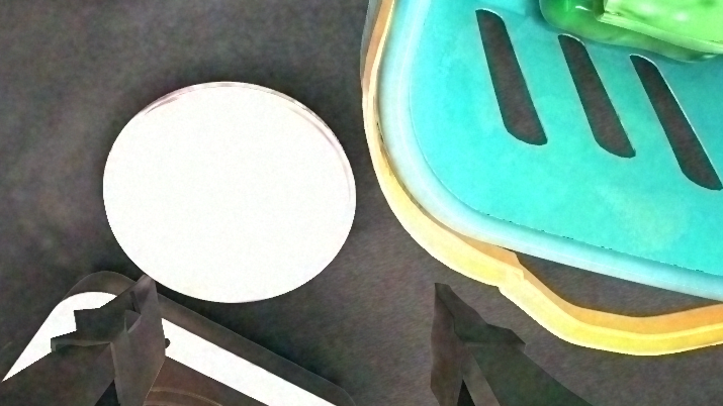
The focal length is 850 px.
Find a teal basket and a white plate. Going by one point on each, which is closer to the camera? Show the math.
Teal basket: pixel (440, 153), depth ≈ 21.4 cm
White plate: pixel (232, 195), depth ≈ 34.1 cm
Compare the depths: 21.4 < 34.1
Answer: teal basket
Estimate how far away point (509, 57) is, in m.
0.326
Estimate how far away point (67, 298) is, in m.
0.327
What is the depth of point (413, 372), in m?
0.403
